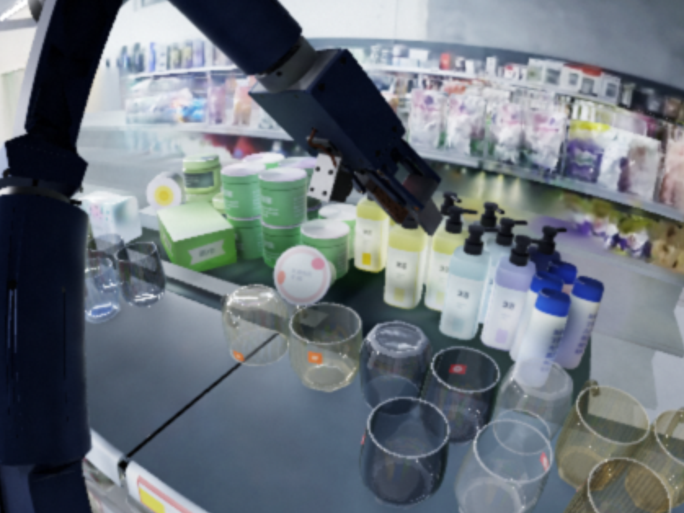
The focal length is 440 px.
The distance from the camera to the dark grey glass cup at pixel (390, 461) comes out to 13 inches.
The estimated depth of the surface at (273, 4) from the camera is 9 inches.
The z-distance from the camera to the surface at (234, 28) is 9 inches.
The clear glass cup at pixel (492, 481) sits 12 inches from the camera.
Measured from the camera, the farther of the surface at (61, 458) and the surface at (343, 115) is the surface at (343, 115).
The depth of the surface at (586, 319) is 22 inches.
